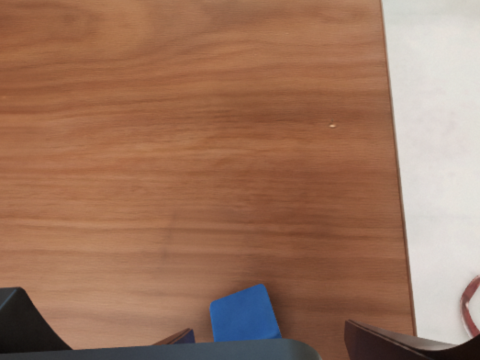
(1) Tell the distance of the fingers tips to the spot at pixel x=4, y=47. Measure in cm. No need to be exact. Answer in JSON.
Solution: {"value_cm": 22}
(2) left/right distance from the fingertips to the spot at pixel x=107, y=112
Measure in cm. No need to be exact. Answer in JSON. Positive means right.
Solution: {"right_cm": -9}
(3) distance camera the spot at pixel x=107, y=112
Measure in cm. No need to be exact. Answer in JSON.
Solution: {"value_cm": 20}
